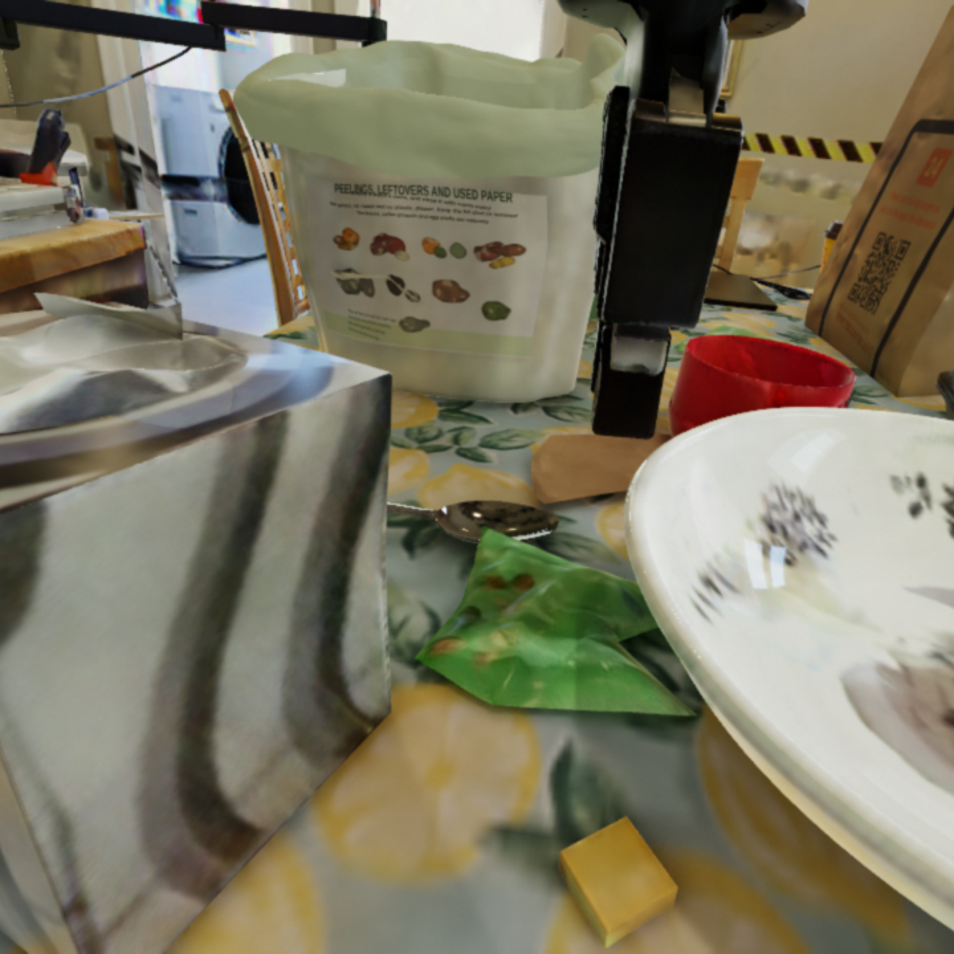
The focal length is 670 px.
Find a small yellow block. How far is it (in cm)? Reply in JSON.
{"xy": [603, 861], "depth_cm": 19.2}
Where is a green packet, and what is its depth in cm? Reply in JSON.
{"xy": [509, 652], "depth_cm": 25.9}
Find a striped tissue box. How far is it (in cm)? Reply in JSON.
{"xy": [118, 539], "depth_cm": 12.4}
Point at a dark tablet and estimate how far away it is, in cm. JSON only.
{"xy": [725, 284], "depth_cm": 109.6}
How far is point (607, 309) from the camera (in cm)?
18.9
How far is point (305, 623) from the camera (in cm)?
18.5
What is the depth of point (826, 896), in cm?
19.8
